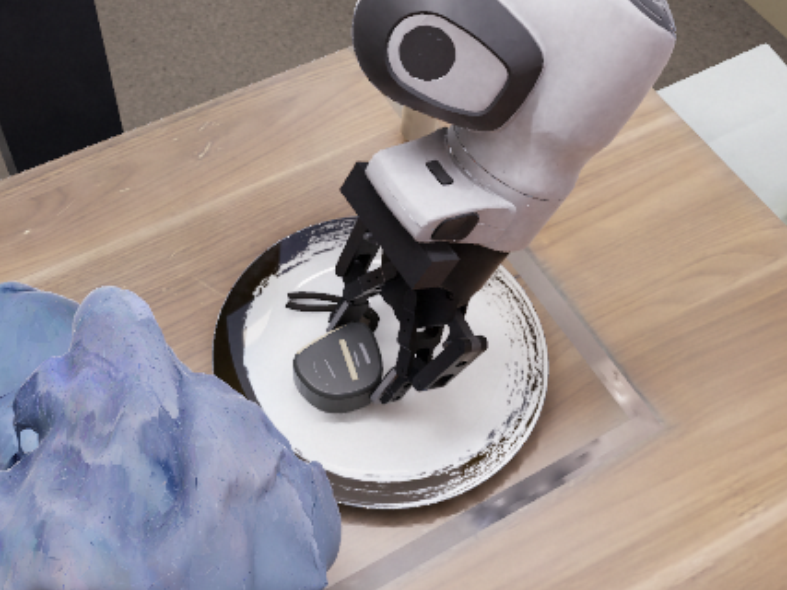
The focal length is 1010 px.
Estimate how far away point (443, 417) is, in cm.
77.4
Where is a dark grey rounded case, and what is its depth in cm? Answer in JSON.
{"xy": [343, 362], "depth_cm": 76.6}
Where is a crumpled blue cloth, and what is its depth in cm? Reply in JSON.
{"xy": [2, 506], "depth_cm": 58.2}
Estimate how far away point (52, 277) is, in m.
0.848
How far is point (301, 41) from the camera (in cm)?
223.0
